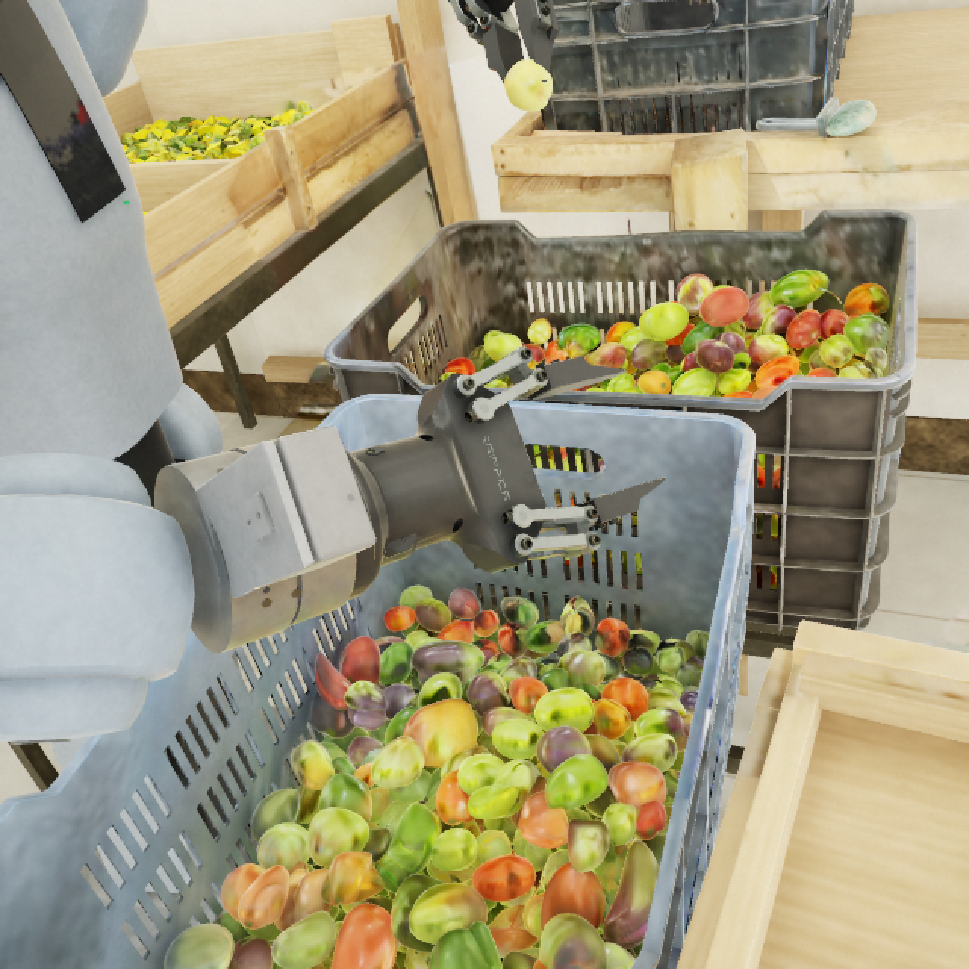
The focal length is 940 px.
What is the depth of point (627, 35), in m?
1.18
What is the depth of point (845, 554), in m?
0.93
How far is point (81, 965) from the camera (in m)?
0.63
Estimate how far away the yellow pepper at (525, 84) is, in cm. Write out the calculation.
Physical size: about 2.9 cm
Edge pixels: (504, 84), (552, 84)
Size in pixels = 552 - 504 = 48 px
Depth = focal length * physical size / size in pixels = 940 * 2.9 / 48 = 56.8 cm
